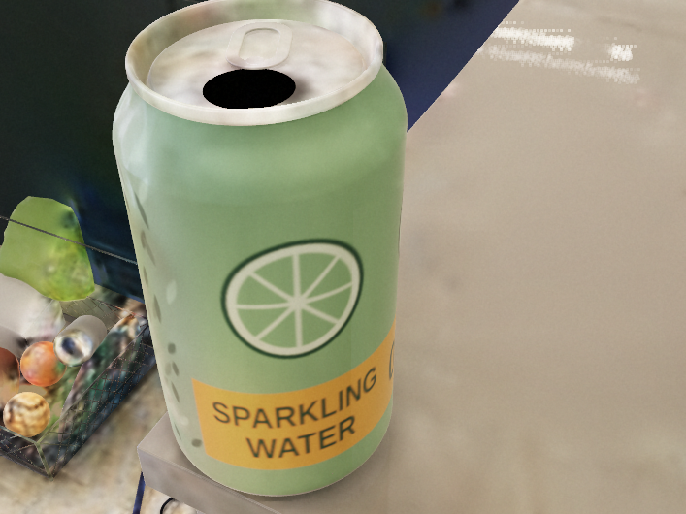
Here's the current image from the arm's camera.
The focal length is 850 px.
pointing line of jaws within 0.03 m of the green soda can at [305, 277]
yes
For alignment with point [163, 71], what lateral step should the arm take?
left: 0.034 m
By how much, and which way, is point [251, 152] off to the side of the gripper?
left: 0.013 m
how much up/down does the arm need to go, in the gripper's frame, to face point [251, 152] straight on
up: 0.042 m
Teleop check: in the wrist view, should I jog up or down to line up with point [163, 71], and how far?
up: 0.056 m
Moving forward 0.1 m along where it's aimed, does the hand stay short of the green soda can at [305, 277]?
no
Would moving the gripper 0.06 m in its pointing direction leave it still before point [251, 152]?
no
